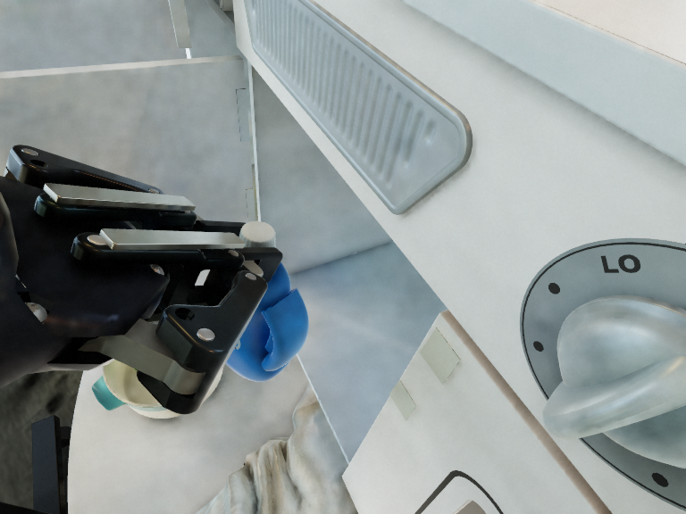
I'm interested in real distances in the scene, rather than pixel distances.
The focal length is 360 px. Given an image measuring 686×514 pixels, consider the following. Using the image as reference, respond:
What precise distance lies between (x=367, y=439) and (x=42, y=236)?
8.55 inches

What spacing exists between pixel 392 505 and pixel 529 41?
0.873 ft

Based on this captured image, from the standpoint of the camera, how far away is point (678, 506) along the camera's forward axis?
0.076 m

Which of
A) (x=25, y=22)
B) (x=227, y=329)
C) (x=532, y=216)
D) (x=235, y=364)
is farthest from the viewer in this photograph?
(x=25, y=22)

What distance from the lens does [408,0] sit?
0.096 meters

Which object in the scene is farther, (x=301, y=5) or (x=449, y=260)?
(x=301, y=5)

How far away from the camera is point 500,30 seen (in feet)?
0.250

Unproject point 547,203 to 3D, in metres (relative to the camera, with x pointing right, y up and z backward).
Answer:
(0.047, 0.012, -0.083)

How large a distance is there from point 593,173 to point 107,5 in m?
0.523

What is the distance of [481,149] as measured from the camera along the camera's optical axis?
95 mm

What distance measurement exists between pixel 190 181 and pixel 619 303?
0.302 m

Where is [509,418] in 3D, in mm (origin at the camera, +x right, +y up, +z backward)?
(53, -51, -113)

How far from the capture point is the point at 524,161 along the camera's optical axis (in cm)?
8.5

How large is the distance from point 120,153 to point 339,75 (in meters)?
0.195

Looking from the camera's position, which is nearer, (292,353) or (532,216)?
(532,216)

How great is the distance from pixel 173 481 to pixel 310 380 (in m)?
0.179

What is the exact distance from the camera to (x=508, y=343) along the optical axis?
10.6 centimetres

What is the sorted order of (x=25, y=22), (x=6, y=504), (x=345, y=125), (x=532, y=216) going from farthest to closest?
(x=6, y=504), (x=25, y=22), (x=345, y=125), (x=532, y=216)

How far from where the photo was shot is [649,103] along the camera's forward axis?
0.058 metres

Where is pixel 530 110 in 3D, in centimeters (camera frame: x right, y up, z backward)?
(4.2, 3.3, -8.0)

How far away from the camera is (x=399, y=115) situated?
11.8 centimetres

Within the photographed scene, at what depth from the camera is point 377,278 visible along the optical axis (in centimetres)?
50.1

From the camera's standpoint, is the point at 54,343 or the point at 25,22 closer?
the point at 54,343
